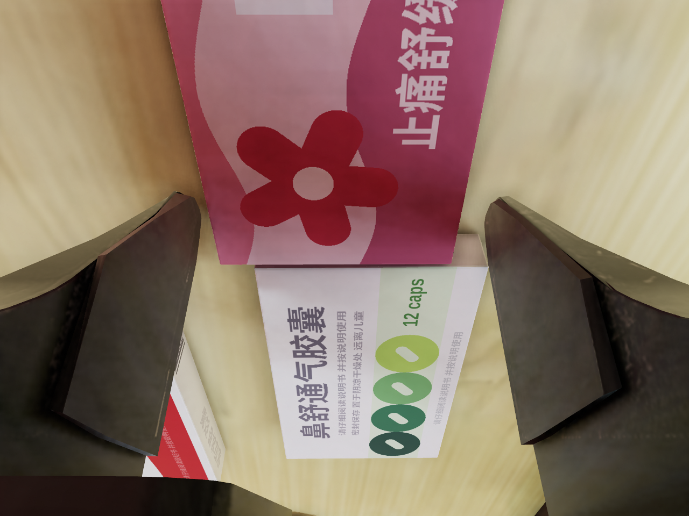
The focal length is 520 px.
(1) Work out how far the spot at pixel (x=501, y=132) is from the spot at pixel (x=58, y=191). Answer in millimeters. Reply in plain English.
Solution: Taking depth into account, the spot at pixel (x=501, y=132) and the spot at pixel (x=58, y=191) are 133 mm apart.
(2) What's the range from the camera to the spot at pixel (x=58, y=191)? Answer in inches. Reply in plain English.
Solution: Seen from the camera, the spot at pixel (x=58, y=191) lies at a depth of 6.3 in.
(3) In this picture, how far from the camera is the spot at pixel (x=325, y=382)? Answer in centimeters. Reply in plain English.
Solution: The estimated depth of the spot at pixel (x=325, y=382) from the camera is 20.3 cm.
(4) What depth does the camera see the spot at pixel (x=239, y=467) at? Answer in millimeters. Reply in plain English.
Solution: The camera is separated from the spot at pixel (x=239, y=467) by 289 mm.
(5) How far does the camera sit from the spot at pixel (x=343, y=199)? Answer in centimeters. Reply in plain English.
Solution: From the viewpoint of this photo, the spot at pixel (x=343, y=199) is 13.7 cm away.
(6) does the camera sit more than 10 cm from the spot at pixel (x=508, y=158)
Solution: Yes.
